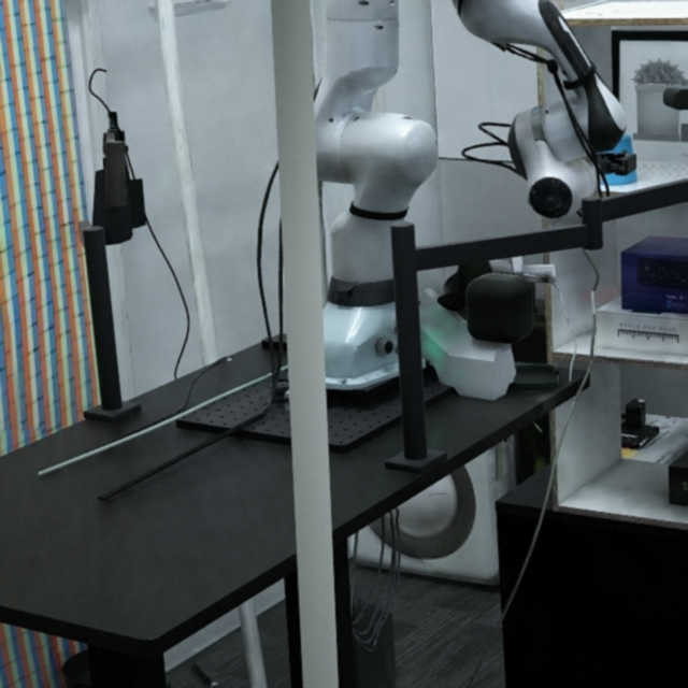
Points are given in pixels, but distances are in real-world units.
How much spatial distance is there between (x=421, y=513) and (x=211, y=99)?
1.068m

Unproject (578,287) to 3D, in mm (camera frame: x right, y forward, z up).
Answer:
(435, 3471, 105)

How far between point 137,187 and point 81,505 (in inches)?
29.47

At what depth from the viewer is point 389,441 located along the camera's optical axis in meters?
2.673

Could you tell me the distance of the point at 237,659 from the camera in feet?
13.449

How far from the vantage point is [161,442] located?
272.3 centimetres

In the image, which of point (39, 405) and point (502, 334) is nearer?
point (502, 334)

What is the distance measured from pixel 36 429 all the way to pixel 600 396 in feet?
3.531

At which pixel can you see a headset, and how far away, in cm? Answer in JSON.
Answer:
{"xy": [504, 301], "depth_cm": 278.6}

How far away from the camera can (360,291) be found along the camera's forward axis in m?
2.828

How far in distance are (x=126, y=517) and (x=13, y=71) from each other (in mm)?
1228

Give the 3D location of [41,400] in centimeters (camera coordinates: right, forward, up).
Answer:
(-57.0, 352.6, -10.6)

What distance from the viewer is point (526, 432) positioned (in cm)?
453.3

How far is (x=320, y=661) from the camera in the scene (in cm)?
172.9

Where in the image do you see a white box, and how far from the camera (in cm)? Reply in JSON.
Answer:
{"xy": [665, 329], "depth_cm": 331.7}

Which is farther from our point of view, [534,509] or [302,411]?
[534,509]

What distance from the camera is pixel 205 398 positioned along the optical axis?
2.921 metres

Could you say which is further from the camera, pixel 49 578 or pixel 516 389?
pixel 516 389

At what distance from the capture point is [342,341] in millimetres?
2797
